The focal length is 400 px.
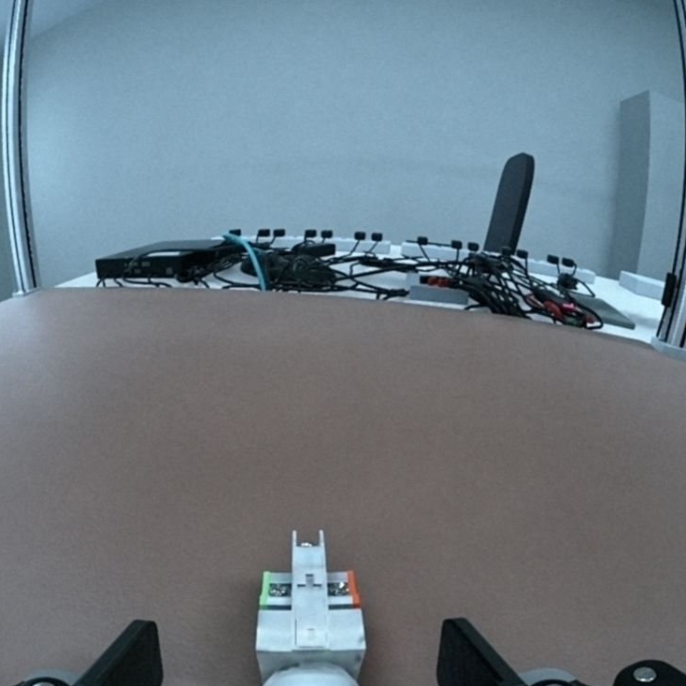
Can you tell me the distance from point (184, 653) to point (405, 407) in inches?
8.55

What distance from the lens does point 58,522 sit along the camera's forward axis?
0.153m

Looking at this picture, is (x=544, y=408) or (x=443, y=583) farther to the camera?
(x=544, y=408)

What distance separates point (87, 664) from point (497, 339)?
0.455 m

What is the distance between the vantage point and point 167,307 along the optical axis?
510mm

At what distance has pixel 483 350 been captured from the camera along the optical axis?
402mm

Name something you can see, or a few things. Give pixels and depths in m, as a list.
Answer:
- push button switch [290, 657]: 0.084 m

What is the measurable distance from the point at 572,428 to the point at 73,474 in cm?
34.1

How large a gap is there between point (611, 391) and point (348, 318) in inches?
11.93

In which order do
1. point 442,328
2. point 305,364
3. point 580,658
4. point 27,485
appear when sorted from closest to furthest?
1. point 580,658
2. point 27,485
3. point 305,364
4. point 442,328

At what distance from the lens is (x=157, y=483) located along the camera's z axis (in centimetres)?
19.2

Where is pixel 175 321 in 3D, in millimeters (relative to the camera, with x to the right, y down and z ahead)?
(-199, -28, 453)

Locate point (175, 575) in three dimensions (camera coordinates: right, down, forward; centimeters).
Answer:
(-7.0, 9.7, 13.9)

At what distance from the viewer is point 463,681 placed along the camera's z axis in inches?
2.62

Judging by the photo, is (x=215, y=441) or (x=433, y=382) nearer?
(x=215, y=441)

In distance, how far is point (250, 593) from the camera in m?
0.135

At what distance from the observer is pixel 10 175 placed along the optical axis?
557mm

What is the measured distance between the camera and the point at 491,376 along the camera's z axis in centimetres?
34.5
